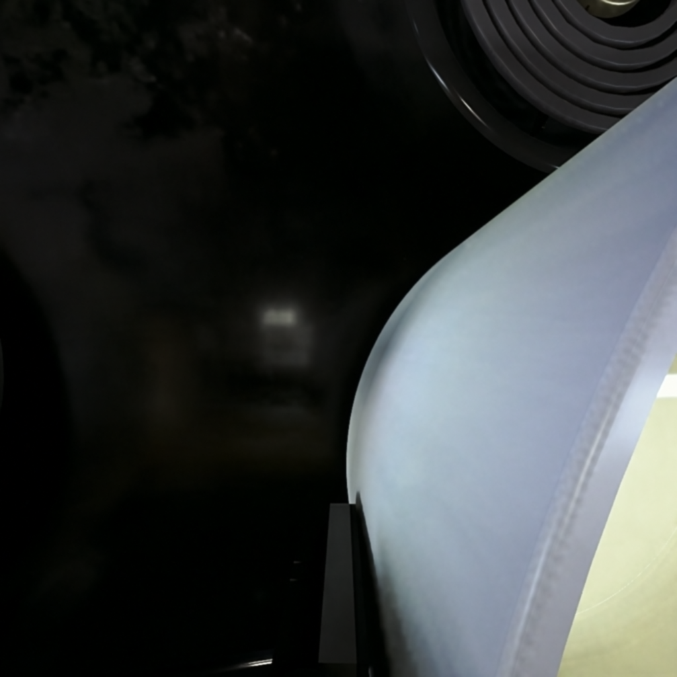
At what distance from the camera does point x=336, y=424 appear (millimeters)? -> 141 mm
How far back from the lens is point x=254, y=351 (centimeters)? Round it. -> 13 cm
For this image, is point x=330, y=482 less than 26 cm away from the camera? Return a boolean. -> true
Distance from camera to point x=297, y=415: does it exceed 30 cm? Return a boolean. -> false
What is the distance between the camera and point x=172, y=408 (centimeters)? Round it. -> 13 cm
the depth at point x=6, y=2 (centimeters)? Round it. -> 12 cm
